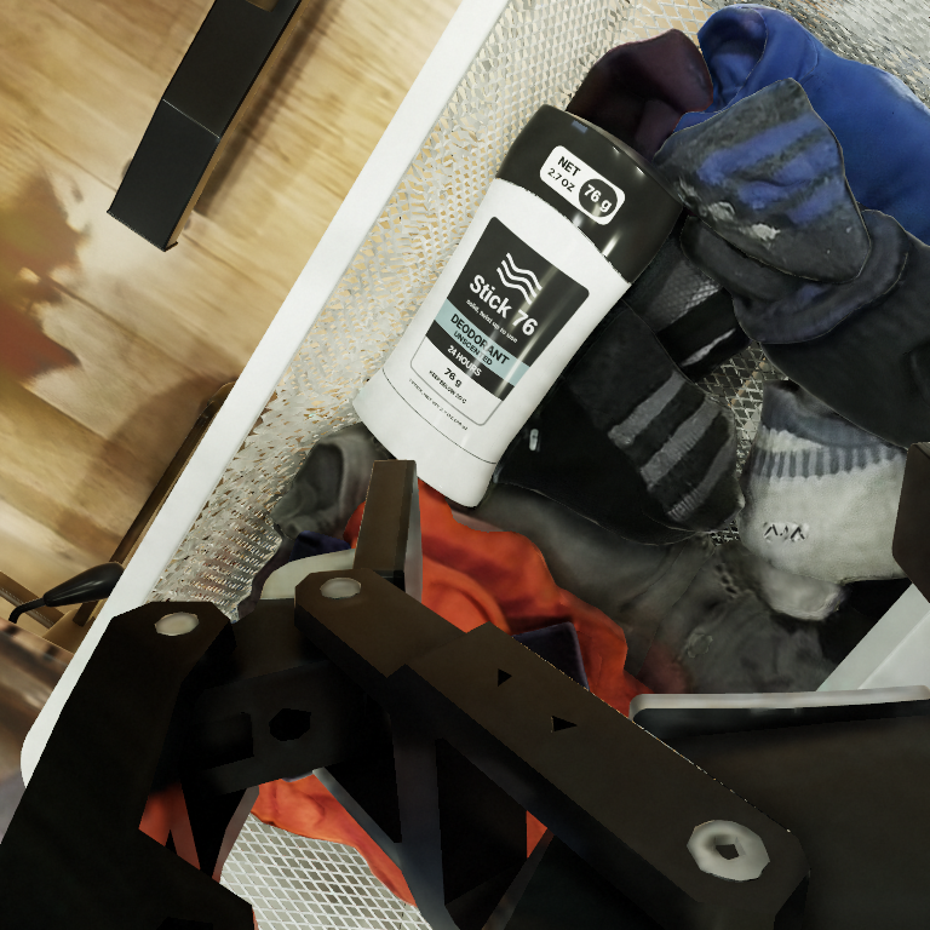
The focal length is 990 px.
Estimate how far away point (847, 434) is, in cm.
38.5
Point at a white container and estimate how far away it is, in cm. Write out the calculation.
Pixel: (501, 349)
Endpoints: (425, 299), (550, 387)
Size in pixels = √((550 − 425)² + (387 − 299)²) = 153 px
Real size ≈ 6.1 cm
Distance = focal length × real size ÷ size in pixels = 990 × 6.1 ÷ 153 = 39.5 cm
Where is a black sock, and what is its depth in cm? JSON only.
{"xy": [592, 474], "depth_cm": 38.8}
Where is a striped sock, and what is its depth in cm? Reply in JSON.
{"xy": [695, 447], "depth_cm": 37.0}
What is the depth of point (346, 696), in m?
0.12
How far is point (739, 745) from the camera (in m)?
0.10
